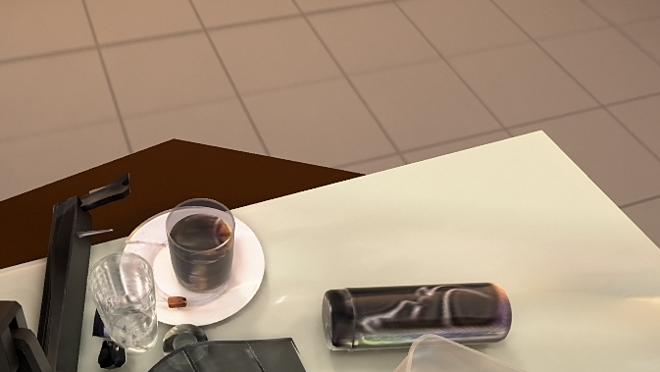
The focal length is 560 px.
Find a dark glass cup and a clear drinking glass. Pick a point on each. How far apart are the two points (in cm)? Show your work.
Dark glass cup: at (203, 248), depth ~ 68.0 cm
Clear drinking glass: at (125, 293), depth ~ 65.5 cm
Gap across the image ~ 10.4 cm
Depth gap = 68.0 - 65.5 = 2.5 cm
Total distance = sqrt(gap across the image**2 + depth gap**2) = sqrt(10.4**2 + 2.5**2) = 10.7 cm
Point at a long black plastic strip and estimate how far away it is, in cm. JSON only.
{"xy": [54, 325], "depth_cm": 64.7}
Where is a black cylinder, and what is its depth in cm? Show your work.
Position in the image: (429, 303)
Edges: (321, 320), (511, 311)
Size in the image = sqrt((511 - 321)**2 + (320 - 311)**2) = 190 px
Physical size ~ 21.8 cm
Distance = focal length * physical size / size in the image = 560 * 21.8 / 190 = 64.3 cm
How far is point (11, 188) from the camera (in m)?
1.807
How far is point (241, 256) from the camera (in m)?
0.751
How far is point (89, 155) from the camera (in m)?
1.912
